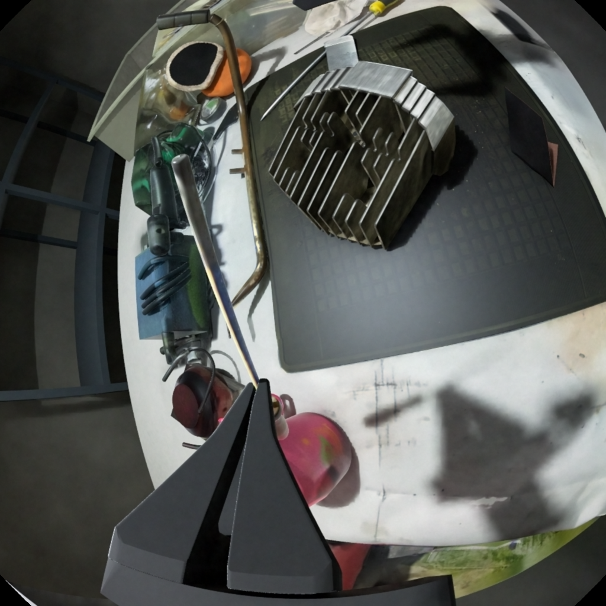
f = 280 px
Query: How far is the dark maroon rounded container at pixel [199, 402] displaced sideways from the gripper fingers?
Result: left: 117 mm
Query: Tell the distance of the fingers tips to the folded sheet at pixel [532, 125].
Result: 328 mm
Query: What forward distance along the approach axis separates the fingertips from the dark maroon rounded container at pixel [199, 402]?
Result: 127 mm
